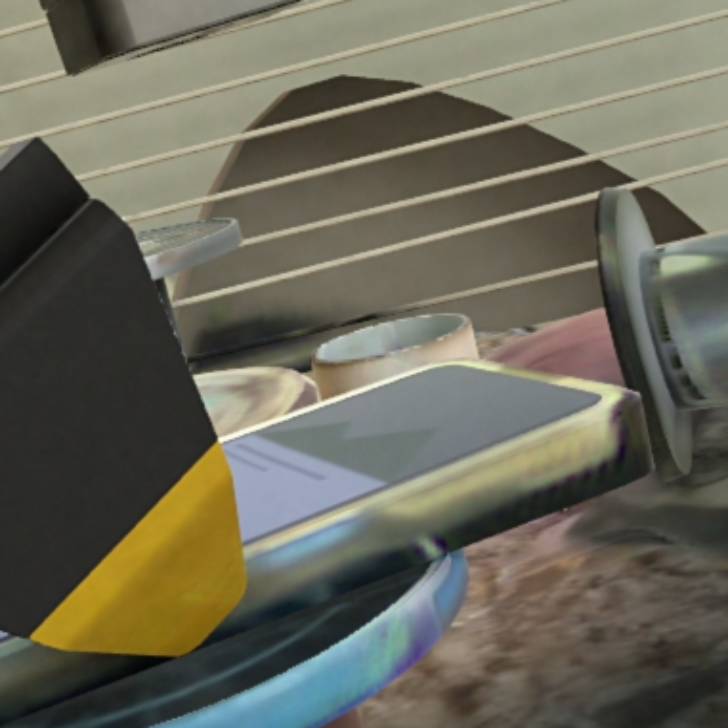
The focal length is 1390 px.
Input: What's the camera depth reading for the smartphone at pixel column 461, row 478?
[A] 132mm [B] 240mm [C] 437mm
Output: [B] 240mm
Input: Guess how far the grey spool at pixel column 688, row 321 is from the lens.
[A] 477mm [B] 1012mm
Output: [A] 477mm
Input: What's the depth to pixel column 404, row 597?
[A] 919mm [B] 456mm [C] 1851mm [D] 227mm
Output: [D] 227mm
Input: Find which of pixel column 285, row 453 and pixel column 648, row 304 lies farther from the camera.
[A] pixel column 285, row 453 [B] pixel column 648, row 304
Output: [B] pixel column 648, row 304
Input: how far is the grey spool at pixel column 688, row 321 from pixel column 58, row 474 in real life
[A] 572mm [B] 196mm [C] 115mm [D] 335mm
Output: [D] 335mm
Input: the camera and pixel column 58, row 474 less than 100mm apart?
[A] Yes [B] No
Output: [B] No
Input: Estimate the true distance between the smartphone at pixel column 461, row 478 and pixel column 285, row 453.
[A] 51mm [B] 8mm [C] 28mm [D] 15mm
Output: [A] 51mm
